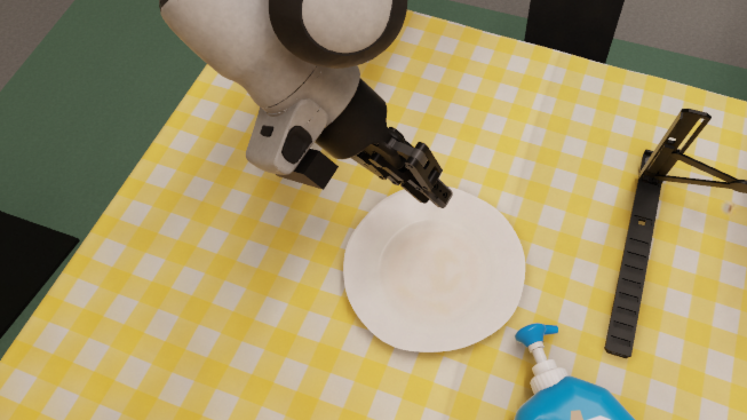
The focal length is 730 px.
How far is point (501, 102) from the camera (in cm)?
97.7
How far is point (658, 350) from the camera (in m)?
0.79
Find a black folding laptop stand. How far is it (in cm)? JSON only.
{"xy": [625, 300], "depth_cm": 81.6}
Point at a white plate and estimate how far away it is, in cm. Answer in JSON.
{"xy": [439, 260], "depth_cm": 84.7}
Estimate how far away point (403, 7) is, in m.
0.54
